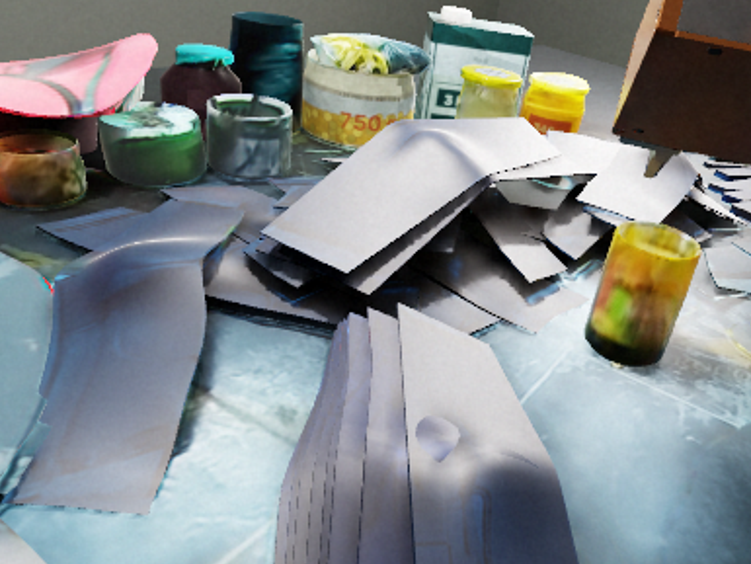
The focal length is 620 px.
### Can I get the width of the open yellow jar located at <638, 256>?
0.060 m

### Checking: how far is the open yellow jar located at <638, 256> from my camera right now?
0.418 m

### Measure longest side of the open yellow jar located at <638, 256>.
0.109 m

